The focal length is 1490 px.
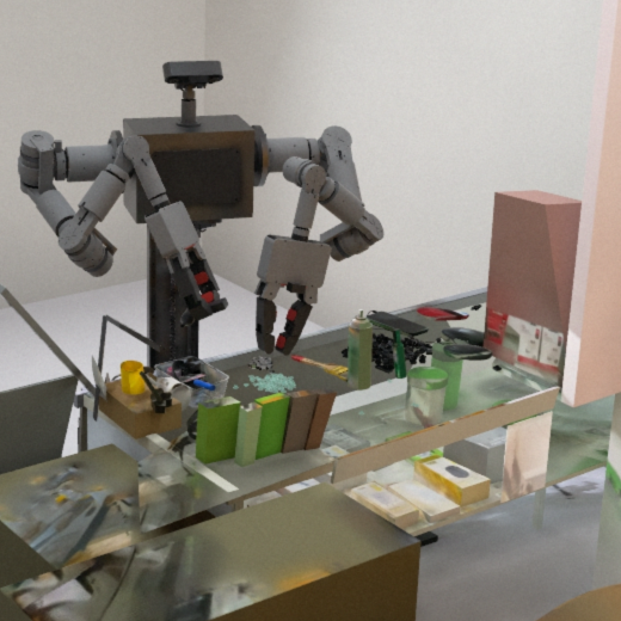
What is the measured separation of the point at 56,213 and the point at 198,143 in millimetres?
417

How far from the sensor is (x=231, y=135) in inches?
154.19

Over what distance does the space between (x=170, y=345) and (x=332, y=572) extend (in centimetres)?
156.6

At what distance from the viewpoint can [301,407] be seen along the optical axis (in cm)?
336.5

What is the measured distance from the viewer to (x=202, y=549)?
118.80 inches

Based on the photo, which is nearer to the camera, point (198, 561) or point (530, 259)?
point (198, 561)

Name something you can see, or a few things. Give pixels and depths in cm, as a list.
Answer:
- narrow box (247, 429): 328.8 cm
- green aerosol can (363, 364): 372.7 cm
- green box (276, 432): 336.7 cm

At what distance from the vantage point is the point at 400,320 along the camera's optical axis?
418.4cm

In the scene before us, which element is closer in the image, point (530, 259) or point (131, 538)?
point (131, 538)

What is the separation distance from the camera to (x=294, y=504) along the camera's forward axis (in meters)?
3.21

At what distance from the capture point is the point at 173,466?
3.31 meters

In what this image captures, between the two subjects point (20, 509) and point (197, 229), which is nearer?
point (20, 509)

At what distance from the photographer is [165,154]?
3.88 meters

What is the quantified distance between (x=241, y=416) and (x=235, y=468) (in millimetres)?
122

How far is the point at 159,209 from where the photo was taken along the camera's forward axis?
3629mm

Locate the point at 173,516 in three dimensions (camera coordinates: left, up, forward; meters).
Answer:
(0.284, -0.427, 3.099)

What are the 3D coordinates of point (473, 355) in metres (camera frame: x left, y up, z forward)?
(-0.432, -0.119, 3.956)

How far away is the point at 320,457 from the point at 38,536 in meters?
0.67
